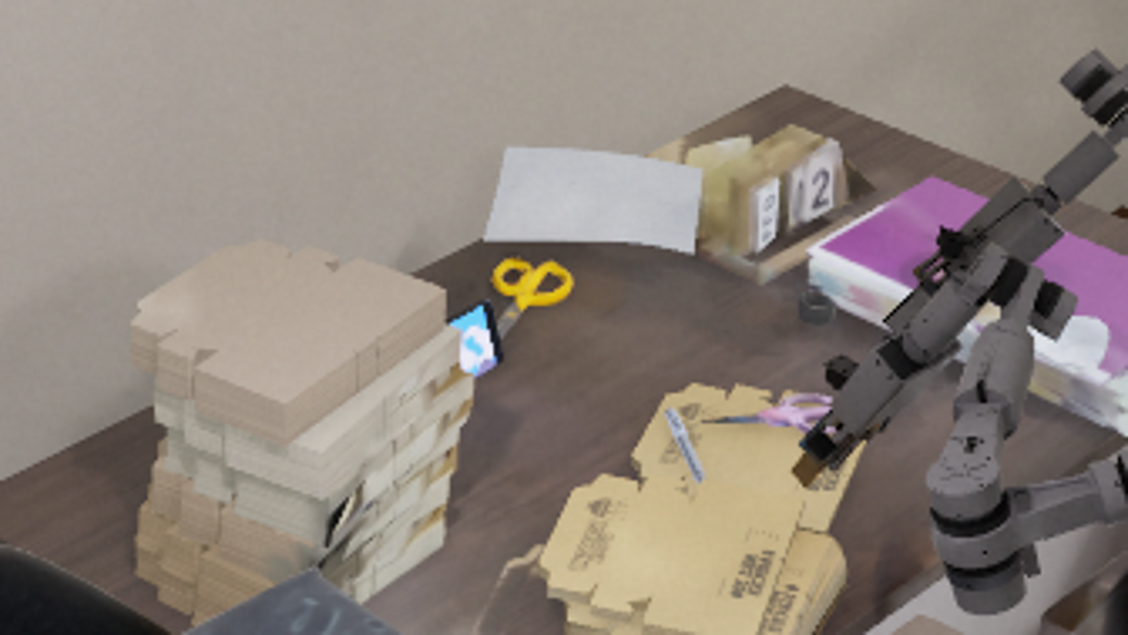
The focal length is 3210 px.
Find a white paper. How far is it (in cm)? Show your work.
Position in the image: (552, 199)
Edges: (497, 192), (698, 205)
Size in the image = √((698 − 497)² + (205 − 192)²) = 201 px
Real size ≈ 24.3 cm
Depth = focal length × real size ÷ size in the image = 3210 × 24.3 ÷ 201 = 388.1 cm
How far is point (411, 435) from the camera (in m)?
3.055
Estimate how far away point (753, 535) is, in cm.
312.8
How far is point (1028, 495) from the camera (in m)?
2.664
